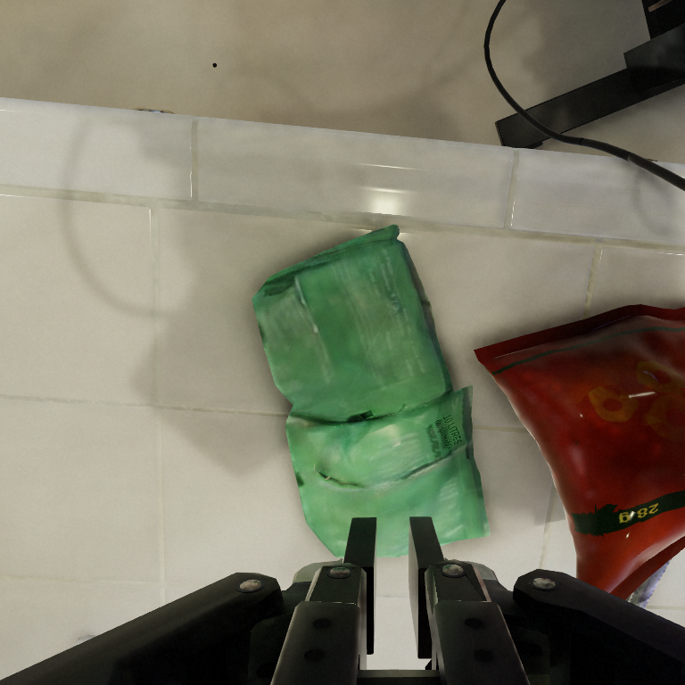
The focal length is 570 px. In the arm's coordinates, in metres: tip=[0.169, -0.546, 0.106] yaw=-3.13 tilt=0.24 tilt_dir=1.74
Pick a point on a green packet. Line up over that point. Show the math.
Green packet: at (372, 419)
Spot straight below the gripper: (382, 395)
Error right in the image ≈ -0.005 m
Error up in the image ≈ -0.014 m
Image right, in the arm's axes = (cos(yaw), sin(yaw)) = (cos(-3.13), sin(-3.13)) = (-1.000, -0.012)
Image up, in the arm's axes = (-sin(yaw), cos(yaw)) = (0.012, -1.000)
Move = error right × image right + error up × image up = -0.005 × (-1.000, -0.012) + (-0.014) × (0.012, -1.000) = (0.005, 0.014) m
Target = tip + move = (0.169, -0.546) + (0.005, 0.014) = (0.174, -0.532) m
Distance to move = √(0.005² + 0.014²) = 0.015 m
Lined up to begin with (within 0.02 m)? 0.015 < 0.02, so yes
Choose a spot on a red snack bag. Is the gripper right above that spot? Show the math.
Red snack bag: at (632, 417)
Spot straight below the gripper: (382, 395)
Error right in the image ≈ 0.106 m
Error up in the image ≈ 0.009 m (as if seen from straight overhead; perspective puts the point's pixel below the landing spot)
Image right, in the arm's axes = (cos(yaw), sin(yaw)) = (cos(-3.13), sin(-3.13)) = (-1.000, -0.012)
Image up, in the arm's axes = (-sin(yaw), cos(yaw)) = (0.012, -1.000)
Move = error right × image right + error up × image up = 0.106 × (-1.000, -0.012) + 0.009 × (0.012, -1.000) = (-0.106, -0.010) m
Target = tip + move = (0.169, -0.546) + (-0.106, -0.010) = (0.063, -0.556) m
Distance to move = √((-0.106)² + (-0.010)²) = 0.106 m
Lined up (within 0.02 m)? 0.106 ≥ 0.02, so no
